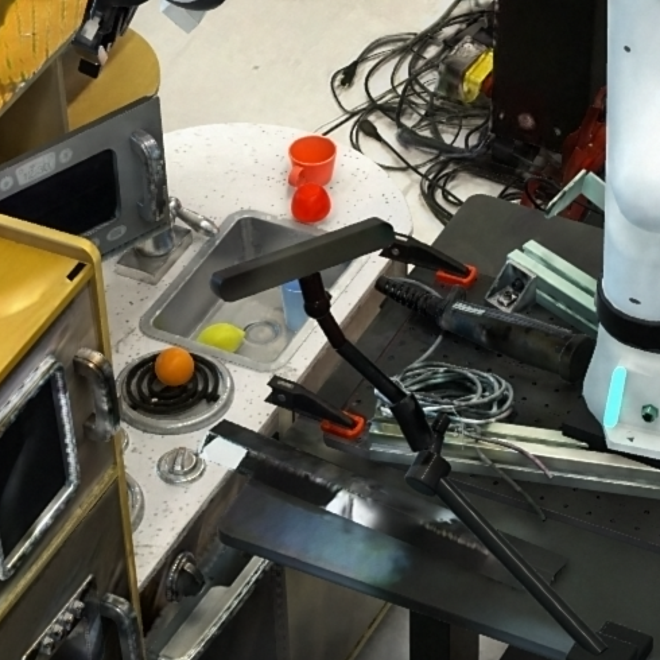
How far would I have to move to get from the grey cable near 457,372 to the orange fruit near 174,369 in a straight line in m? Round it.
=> About 0.4 m.
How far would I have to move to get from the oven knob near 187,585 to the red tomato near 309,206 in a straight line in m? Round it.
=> About 0.6 m.
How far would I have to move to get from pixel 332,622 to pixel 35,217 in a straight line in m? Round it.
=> About 0.8 m.
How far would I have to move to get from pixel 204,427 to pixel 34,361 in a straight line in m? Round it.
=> About 0.5 m.
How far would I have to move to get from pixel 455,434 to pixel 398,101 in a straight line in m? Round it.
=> About 1.8 m.
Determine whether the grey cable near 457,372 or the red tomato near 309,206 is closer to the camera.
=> The grey cable.
